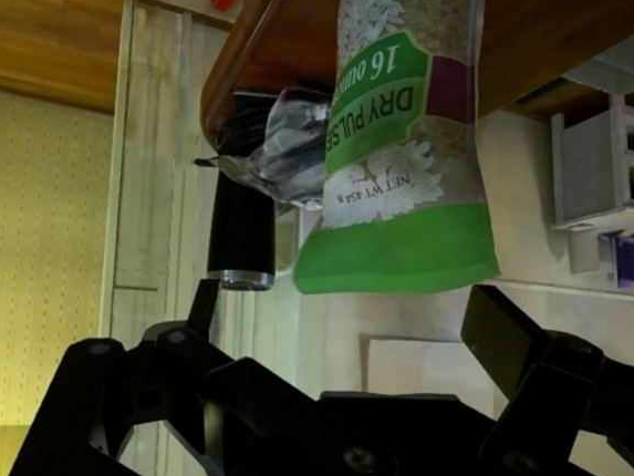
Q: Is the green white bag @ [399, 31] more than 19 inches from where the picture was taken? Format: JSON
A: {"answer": false}
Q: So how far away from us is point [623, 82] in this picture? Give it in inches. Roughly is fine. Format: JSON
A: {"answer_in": 46}
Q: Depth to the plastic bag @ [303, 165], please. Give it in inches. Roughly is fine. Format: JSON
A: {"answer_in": 18}
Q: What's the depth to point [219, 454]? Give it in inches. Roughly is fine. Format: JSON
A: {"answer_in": 4}
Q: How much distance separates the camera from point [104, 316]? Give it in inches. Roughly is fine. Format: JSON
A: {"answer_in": 57}
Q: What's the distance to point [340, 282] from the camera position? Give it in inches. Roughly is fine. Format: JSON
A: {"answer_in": 11}
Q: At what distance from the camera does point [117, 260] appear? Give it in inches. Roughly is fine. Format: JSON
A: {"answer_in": 60}
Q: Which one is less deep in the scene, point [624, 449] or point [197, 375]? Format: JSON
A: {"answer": "point [197, 375]"}
